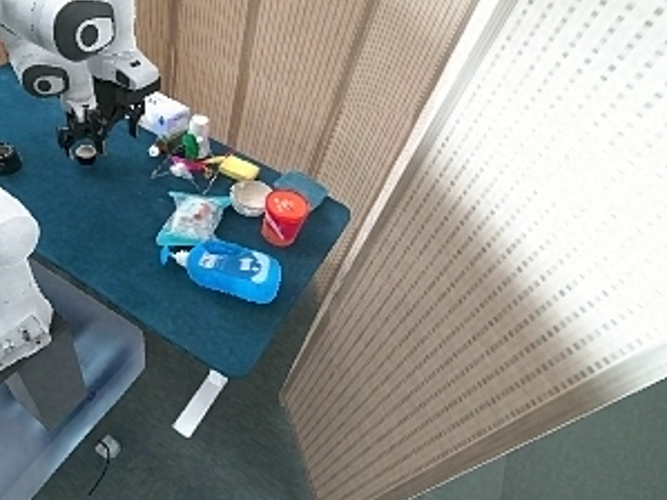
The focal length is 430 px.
Please report the distance between the lens and the black teapot at 7,159. Measure in mm. -> 1020
Give me the range from the camera to the surface at 259,202. Measure in mm. -> 1273
How far do you reckon the black teapot at 7,159 is from the surface at 259,202, in mm? -> 735
Estimate the camera's range to the blue pump bottle at 244,266. Measure in mm. -> 1028
How far away from the viewer does the surface at 65,362 sit, in mm? -> 919
is the surface at 197,208 nearer to camera compared to the surface at 1,360
Write 1 for yes and 0 for no. -> 0
How far does the camera sit from the surface at 264,273, in mm? -> 1037
